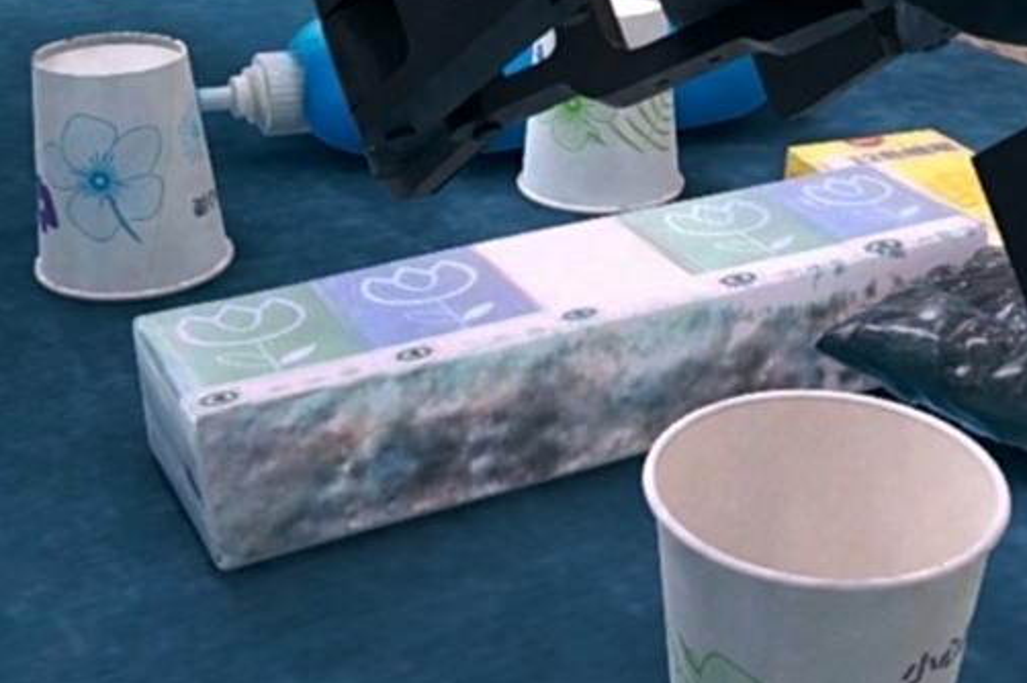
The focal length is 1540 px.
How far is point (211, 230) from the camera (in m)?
0.575
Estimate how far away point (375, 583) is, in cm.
40.6
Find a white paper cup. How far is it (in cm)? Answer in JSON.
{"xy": [154, 164], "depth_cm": 54.7}
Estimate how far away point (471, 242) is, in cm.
61.3
